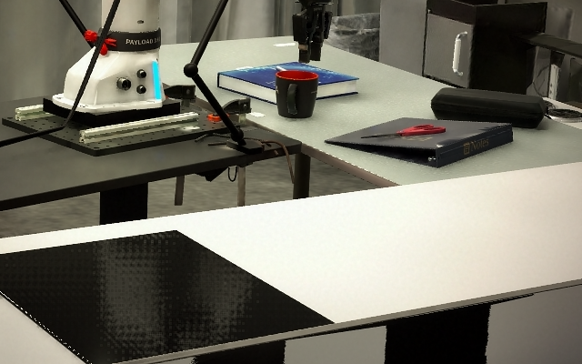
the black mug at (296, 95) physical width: 0.08 m
